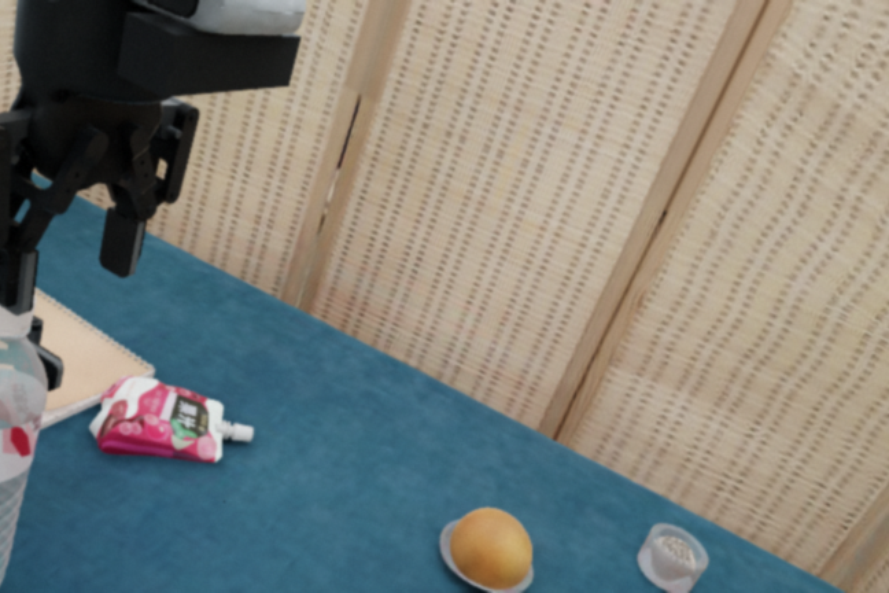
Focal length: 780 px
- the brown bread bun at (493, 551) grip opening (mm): 74
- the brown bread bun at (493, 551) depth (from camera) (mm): 672
